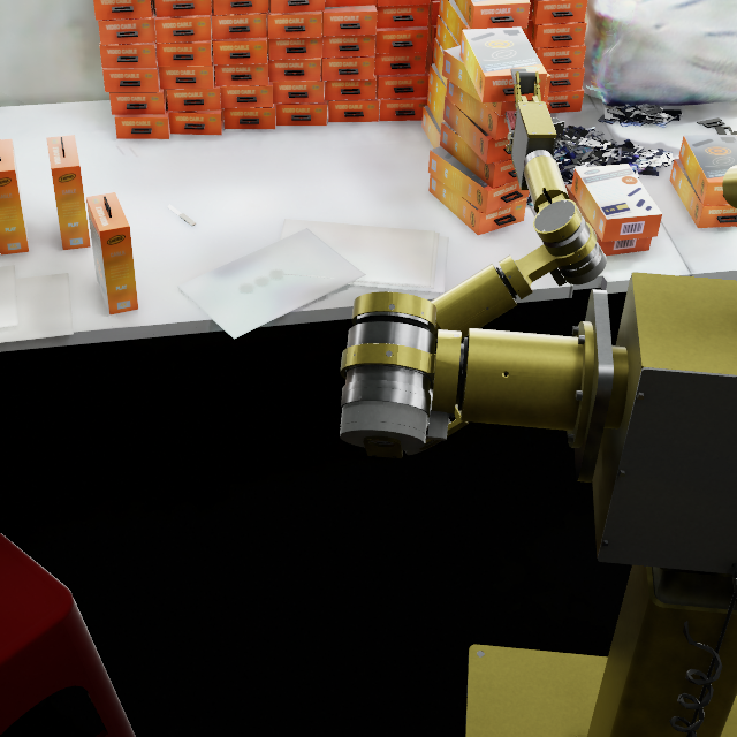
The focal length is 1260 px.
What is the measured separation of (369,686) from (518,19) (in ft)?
4.035

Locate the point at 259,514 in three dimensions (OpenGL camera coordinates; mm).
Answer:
(-230, -308, -2666)

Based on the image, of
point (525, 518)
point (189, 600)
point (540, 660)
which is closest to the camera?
point (540, 660)

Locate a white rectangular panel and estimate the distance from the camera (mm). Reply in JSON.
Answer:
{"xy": [255, 310], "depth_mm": 1994}

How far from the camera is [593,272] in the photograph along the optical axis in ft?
5.541

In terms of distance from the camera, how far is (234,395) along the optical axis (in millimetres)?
2946

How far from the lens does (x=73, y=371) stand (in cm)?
299.0

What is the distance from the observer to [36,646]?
74.05 inches

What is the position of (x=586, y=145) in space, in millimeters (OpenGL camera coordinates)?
(409, 418, -2367)

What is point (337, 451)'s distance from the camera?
2816 millimetres

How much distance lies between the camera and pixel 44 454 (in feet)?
9.112

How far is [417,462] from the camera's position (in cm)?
280.1

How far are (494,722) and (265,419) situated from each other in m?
1.097

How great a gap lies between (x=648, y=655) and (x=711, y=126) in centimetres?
128.4

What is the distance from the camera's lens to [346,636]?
2.434 meters

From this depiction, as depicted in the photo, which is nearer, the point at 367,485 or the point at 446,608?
the point at 446,608

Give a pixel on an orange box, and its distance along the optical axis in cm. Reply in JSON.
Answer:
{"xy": [507, 212], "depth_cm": 218.0}

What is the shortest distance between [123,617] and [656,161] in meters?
1.342

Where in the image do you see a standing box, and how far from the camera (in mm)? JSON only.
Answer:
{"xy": [113, 228], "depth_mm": 1879}
